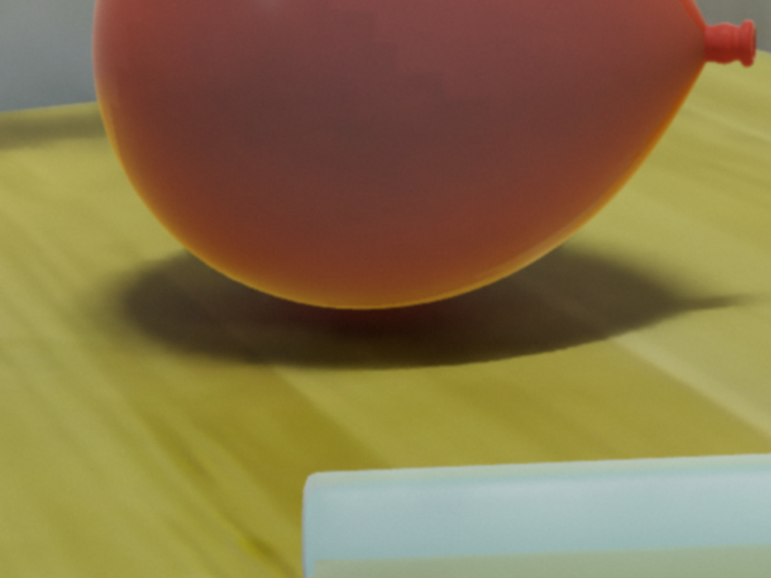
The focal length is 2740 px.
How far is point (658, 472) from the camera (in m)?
0.43
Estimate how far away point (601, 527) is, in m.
0.42
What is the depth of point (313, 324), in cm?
69.3
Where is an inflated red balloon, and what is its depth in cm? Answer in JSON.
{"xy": [224, 50], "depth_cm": 63.6}
